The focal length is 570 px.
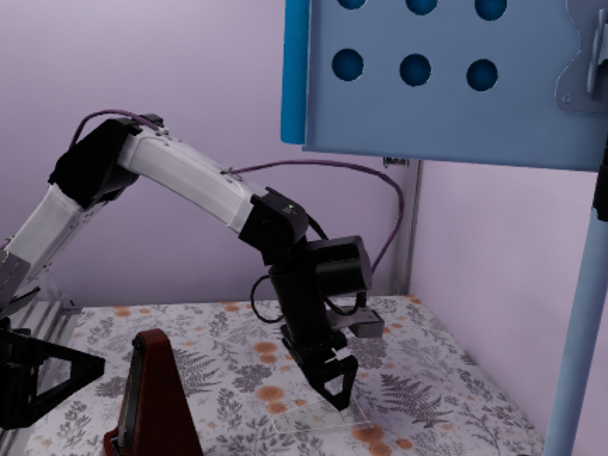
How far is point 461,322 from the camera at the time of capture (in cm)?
107.7

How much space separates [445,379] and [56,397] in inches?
25.94

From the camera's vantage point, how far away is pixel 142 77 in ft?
3.65

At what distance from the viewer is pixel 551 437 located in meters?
0.37

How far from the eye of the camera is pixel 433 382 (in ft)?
3.14

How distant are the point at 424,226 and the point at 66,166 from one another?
2.470 ft

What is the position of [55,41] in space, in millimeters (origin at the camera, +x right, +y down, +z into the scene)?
(-425, -333, 1072)

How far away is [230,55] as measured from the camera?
3.689 feet

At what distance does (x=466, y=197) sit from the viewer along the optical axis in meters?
1.05

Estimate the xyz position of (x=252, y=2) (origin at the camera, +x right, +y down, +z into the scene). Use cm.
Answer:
(-8.9, -43.4, 110.2)

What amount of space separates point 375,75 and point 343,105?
0.03m

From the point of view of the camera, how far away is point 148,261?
1212mm

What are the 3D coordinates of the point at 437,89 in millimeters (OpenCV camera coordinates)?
(88, -90, 356)

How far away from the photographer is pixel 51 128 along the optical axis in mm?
1112

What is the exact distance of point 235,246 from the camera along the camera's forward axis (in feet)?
4.05
